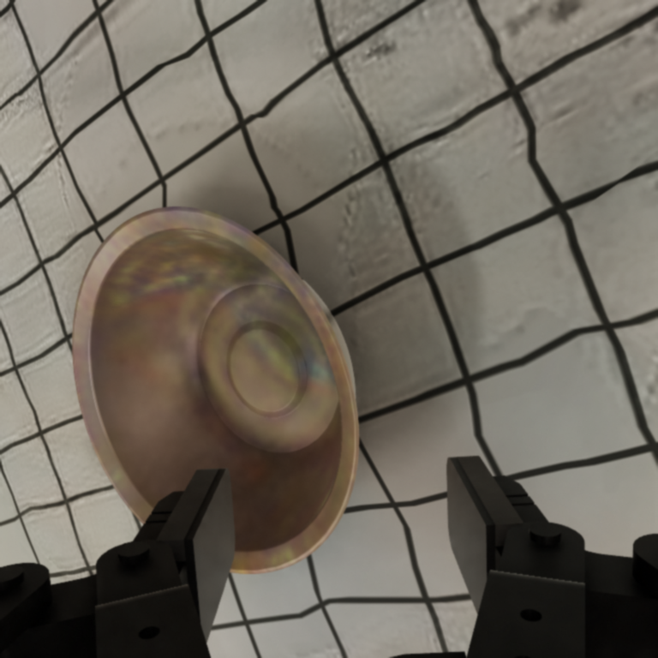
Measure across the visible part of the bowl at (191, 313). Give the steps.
True size ≈ 13.0 cm
Edge pixels: (185, 206), (247, 573)
Size in the image = √((247 - 185)² + (573 - 206)²) = 372 px
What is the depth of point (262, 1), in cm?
24.1
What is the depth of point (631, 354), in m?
0.197
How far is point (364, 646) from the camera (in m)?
0.267
